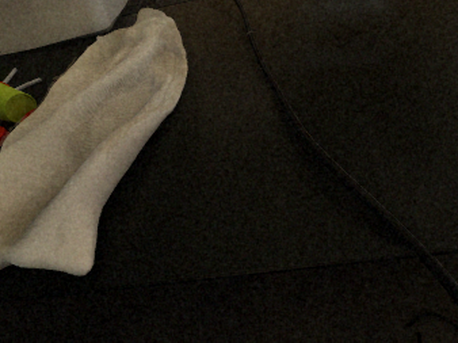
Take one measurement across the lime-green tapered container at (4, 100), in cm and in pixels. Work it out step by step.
Physical size ≈ 4.1 cm
Edge pixels: (1, 119), (7, 85)
Apparent size = √((7 - 1)² + (119 - 85)²) = 35 px
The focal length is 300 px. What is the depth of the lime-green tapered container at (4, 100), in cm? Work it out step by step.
Depth = focal length · physical size / apparent size = 300 · 4.1 / 35 = 35.1 cm
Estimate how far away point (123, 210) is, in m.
0.235
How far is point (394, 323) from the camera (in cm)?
75.9
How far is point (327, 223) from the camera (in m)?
0.195
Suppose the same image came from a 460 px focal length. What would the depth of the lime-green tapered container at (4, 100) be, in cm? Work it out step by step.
Depth = focal length · physical size / apparent size = 460 · 4.1 / 35 = 53.9 cm
